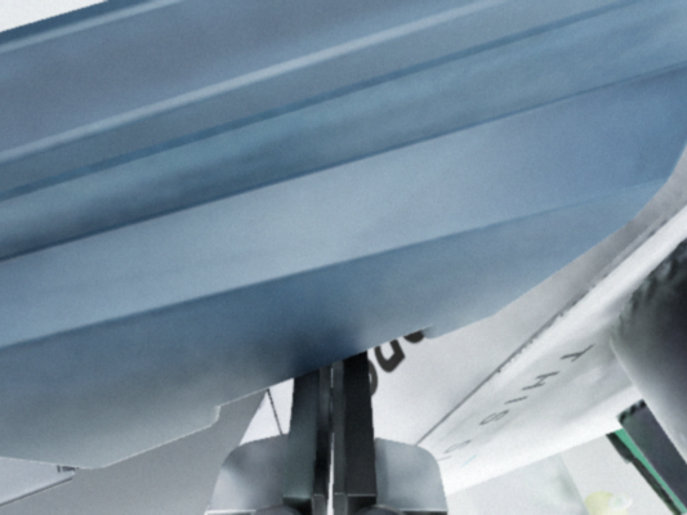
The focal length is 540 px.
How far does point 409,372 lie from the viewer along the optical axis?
0.212 m

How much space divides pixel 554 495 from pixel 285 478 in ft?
1.737

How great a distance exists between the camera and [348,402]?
0.316 ft

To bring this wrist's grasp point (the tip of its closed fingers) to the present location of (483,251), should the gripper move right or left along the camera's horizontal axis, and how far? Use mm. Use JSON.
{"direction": "right", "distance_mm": 25}

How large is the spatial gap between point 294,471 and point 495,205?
5.2 centimetres

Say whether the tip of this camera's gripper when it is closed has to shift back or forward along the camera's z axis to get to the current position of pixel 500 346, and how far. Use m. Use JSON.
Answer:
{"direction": "forward", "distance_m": 0.054}

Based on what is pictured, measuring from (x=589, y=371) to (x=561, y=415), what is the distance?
0.067 metres

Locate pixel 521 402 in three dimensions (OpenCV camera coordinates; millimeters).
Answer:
(66, 54, 201)

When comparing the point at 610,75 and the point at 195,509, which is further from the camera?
the point at 195,509

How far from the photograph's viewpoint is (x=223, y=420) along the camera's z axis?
33.5 centimetres

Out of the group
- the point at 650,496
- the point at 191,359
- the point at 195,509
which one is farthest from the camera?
the point at 650,496

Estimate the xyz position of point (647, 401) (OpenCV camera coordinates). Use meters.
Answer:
(0.090, 0.043, 0.160)

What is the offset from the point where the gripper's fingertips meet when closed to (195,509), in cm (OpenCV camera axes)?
(-12.7, 19.9, 34.9)

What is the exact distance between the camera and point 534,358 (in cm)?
16.1

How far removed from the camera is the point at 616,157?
3.22 inches

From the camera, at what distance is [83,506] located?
35.8 cm

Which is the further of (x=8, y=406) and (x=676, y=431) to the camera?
(x=676, y=431)

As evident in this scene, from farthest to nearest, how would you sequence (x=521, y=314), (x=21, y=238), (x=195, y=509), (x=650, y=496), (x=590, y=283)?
1. (x=650, y=496)
2. (x=195, y=509)
3. (x=521, y=314)
4. (x=590, y=283)
5. (x=21, y=238)

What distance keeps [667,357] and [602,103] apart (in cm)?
9.0

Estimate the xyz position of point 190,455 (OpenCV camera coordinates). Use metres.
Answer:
(-0.104, 0.134, 0.360)

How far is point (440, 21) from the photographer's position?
0.046 meters

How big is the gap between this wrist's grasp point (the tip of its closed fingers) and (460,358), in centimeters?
8.3

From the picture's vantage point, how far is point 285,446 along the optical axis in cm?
9.2

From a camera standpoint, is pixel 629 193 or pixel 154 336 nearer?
pixel 154 336

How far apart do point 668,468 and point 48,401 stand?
354 millimetres

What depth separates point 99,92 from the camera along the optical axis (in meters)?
0.040

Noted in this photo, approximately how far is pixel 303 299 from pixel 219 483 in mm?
37
